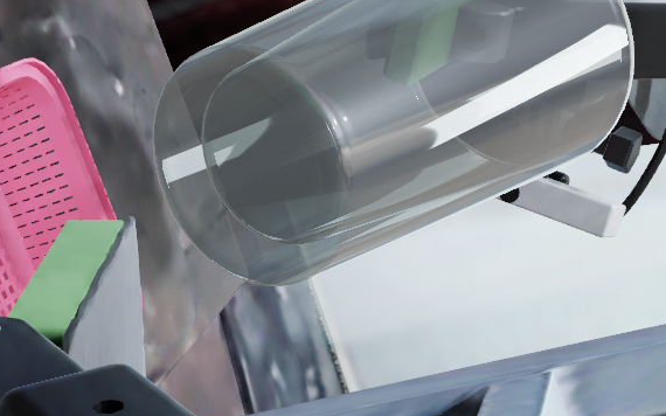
Prompt: What depth does the camera see the spot at pixel (619,154) at?
Options: 93.7 centimetres | 25.7 centimetres | 49.0 centimetres | 13.4 centimetres
Response: 49.0 centimetres

Prompt: What depth does the camera see the spot at pixel (196,257) at?
Options: 144.3 centimetres | 252.3 centimetres | 82.6 centimetres
Response: 82.6 centimetres

Prompt: What depth does the camera see the spot at pixel (262,348) at?
Options: 211.7 centimetres | 144.6 centimetres
Response: 211.7 centimetres

Prompt: What depth does the camera see the spot at pixel (223,360) at?
Options: 957.8 centimetres | 199.0 centimetres | 436.6 centimetres | 90.7 centimetres
Response: 199.0 centimetres

Prompt: What depth does the camera see the spot at pixel (173,406) at?
Options: 3.7 centimetres | 9.9 centimetres | 6.1 centimetres
Response: 9.9 centimetres

Prompt: What depth does the camera see the spot at pixel (118,332) at?
Options: 15.1 centimetres | 21.6 centimetres | 30.7 centimetres
Response: 15.1 centimetres

Prompt: How far off is the spot at pixel (525,358) from whoever took this picture?
Options: 95.3 centimetres | 181.0 centimetres
Response: 95.3 centimetres

